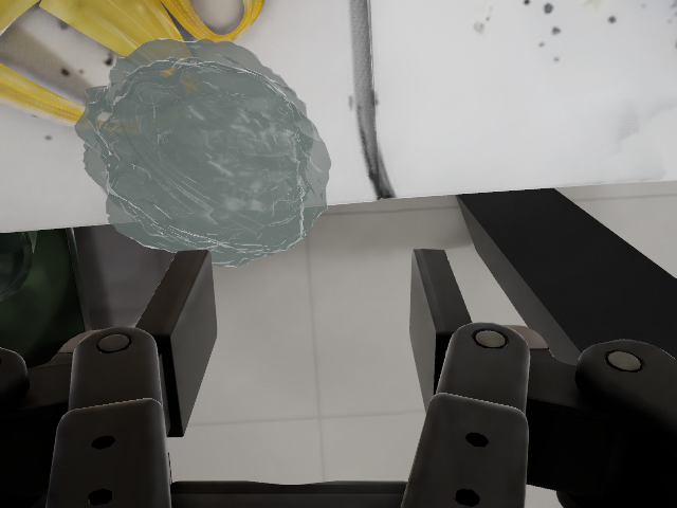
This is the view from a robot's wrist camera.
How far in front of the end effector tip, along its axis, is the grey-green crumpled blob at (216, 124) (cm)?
That'd be 18.8 cm.
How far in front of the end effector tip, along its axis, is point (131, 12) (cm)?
That'd be 22.5 cm.
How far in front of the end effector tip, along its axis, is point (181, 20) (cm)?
That'd be 23.1 cm.
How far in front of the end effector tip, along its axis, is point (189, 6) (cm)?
That'd be 23.1 cm.
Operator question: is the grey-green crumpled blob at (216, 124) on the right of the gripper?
No
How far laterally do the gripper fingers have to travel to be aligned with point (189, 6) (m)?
0.070 m to the left, approximately.
